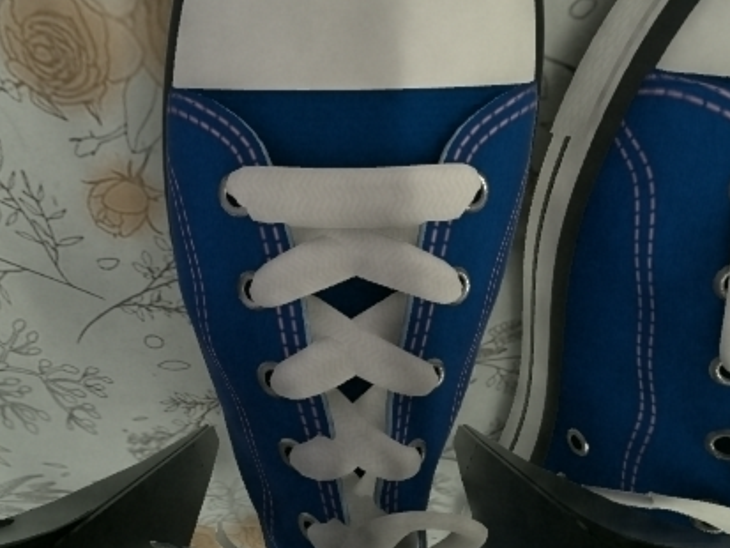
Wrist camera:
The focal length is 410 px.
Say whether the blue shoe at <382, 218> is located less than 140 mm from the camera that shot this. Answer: Yes
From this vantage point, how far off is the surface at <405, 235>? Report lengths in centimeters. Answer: Around 7.9 cm
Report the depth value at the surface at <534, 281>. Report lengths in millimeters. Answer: Around 122 mm
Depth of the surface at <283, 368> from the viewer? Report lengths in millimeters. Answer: Around 77 mm
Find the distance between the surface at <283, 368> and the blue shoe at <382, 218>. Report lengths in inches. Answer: Around 1.3 in
